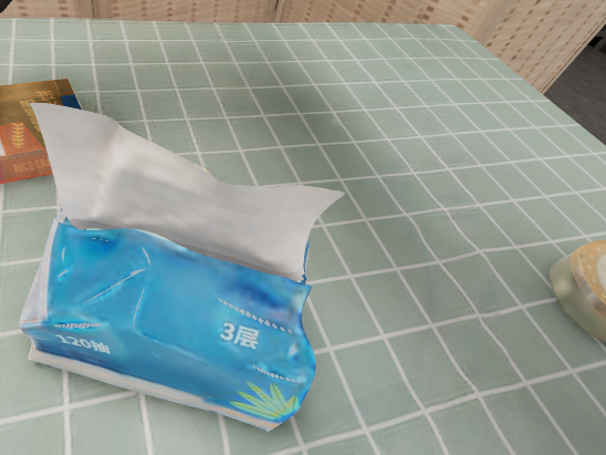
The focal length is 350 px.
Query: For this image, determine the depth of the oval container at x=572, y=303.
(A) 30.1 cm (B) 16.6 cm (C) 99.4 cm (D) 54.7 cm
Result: (A)
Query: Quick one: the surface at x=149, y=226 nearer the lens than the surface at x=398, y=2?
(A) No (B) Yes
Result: (B)
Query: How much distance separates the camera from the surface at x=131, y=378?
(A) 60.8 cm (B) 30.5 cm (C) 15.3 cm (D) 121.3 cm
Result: (C)
